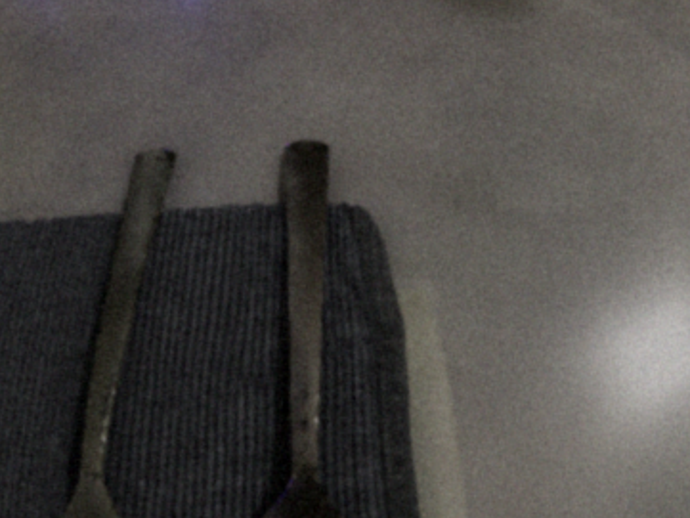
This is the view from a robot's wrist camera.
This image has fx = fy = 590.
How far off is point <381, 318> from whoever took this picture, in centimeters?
17.6 centimeters.
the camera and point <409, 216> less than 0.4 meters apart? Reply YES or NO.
YES.
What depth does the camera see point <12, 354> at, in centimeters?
16.4 centimeters.
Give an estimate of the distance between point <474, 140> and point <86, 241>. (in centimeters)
14.9 centimeters.
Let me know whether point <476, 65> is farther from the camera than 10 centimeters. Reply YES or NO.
YES.
